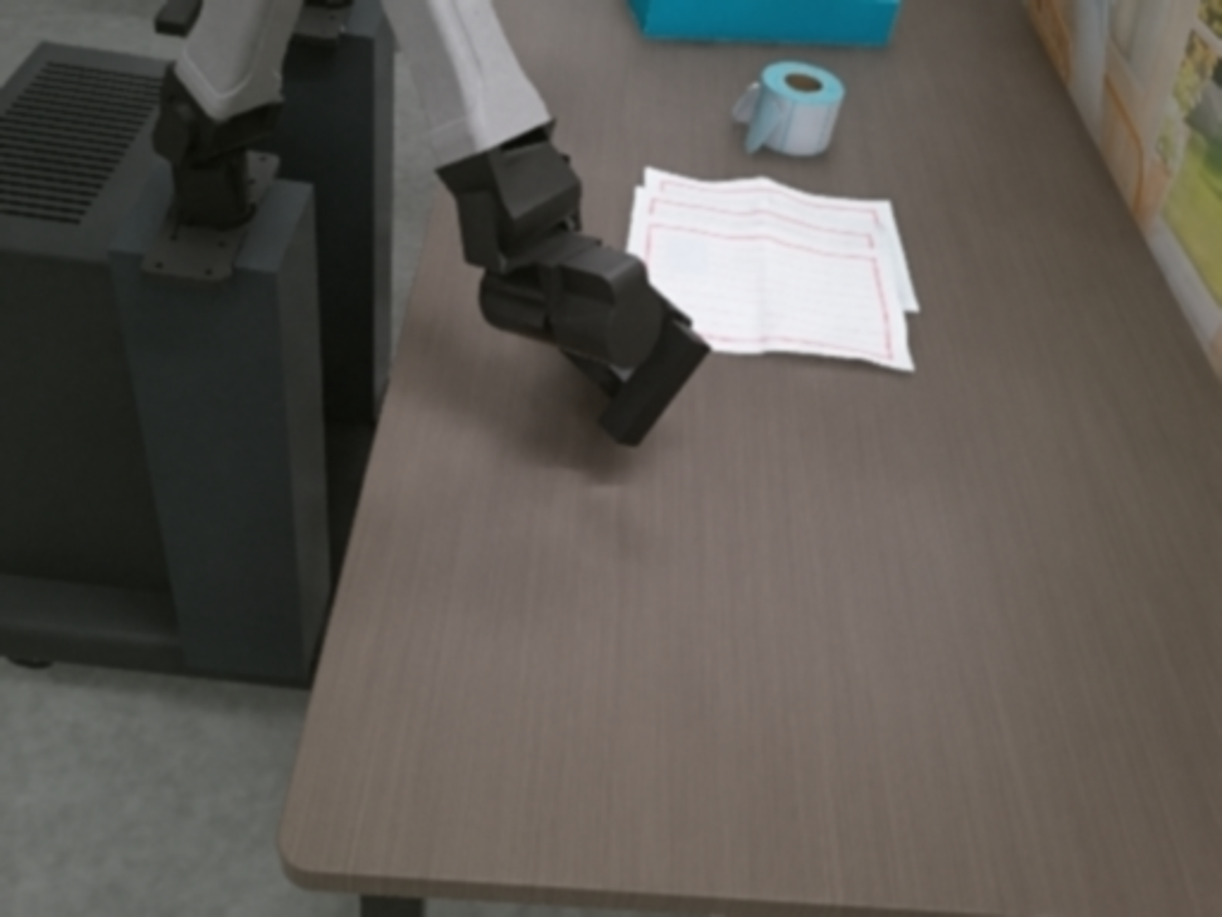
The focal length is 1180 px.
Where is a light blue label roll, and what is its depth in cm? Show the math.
Location: (786, 89)
Endpoints: (785, 152), (807, 64)
Size in pixels = √((807 - 785)² + (152 - 64)²) = 91 px
True size ≈ 10.2 cm
Distance = focal length · true size / size in pixels = 1180 · 10.2 / 91 = 132.3 cm
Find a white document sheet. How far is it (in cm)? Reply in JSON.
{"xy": [698, 275], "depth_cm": 105.3}
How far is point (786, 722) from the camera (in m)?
0.743
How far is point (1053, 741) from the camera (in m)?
0.762
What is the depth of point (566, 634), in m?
0.768
